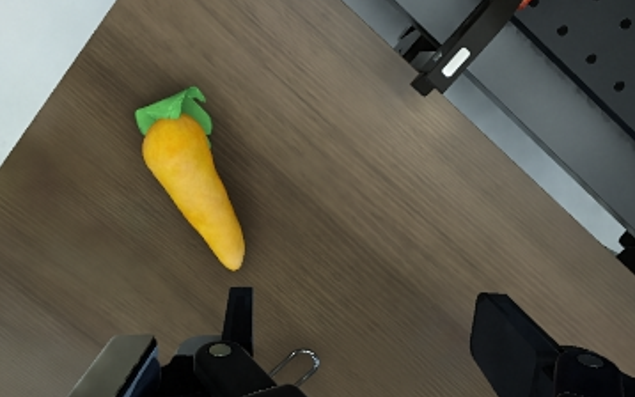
### What depth would a depth sensor at the camera report for the yellow-orange carrot seen at (176, 167), in millimetres?
Roughly 331 millimetres.

### What depth would a depth sensor at the camera report for pixel (307, 326), in millimetres?
Roughly 409 millimetres.

### What depth would a depth sensor at the camera report for pixel (543, 241), in millimetres?
Roughly 407 millimetres.

### What depth would a depth sensor at the camera report for pixel (534, 77), in millimetres?
Roughly 375 millimetres.

### What depth would a depth sensor at the camera report for pixel (290, 243), in millimetres?
Roughly 391 millimetres.

### What depth would a depth sensor at the camera report for pixel (224, 139), in millimetres?
Roughly 369 millimetres.

### From the viewpoint of this shot, is pixel (39, 146) under 840 millimetres away? Answer yes or no.
Yes.

